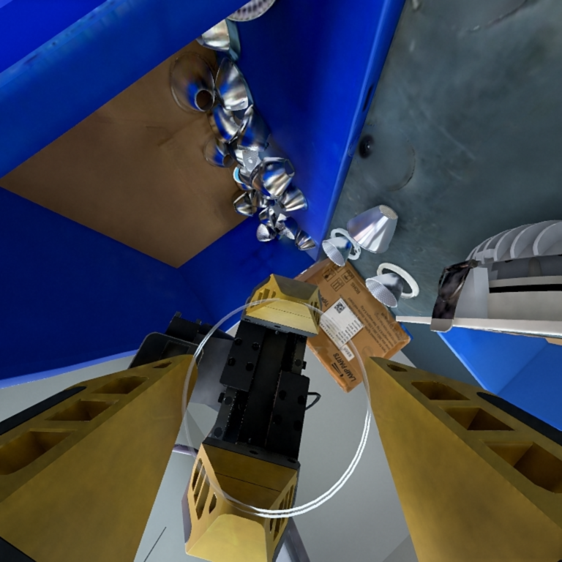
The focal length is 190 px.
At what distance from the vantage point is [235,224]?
73.4cm

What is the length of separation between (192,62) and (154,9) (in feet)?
1.106

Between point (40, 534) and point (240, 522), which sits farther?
point (240, 522)

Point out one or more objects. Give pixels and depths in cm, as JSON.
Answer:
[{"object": "silver reflector", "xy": [366, 227], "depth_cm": 27.9}, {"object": "white trim ring", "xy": [379, 272], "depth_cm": 42.3}]

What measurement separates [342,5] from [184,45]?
16.0 cm

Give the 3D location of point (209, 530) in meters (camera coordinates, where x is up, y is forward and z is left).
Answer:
(-0.086, 0.067, 0.025)

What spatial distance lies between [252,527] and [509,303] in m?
0.185

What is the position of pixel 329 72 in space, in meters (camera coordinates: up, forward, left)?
(0.215, 0.200, -0.050)

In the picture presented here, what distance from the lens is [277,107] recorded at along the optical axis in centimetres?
29.3

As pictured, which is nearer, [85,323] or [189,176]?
[85,323]

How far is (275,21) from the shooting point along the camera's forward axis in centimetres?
20.5

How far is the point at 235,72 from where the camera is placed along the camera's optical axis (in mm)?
309

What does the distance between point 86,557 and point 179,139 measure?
515mm

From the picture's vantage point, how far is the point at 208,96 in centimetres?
36.4

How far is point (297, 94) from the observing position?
0.248 meters

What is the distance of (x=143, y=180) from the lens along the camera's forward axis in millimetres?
405

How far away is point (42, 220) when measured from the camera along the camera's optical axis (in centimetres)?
32.8
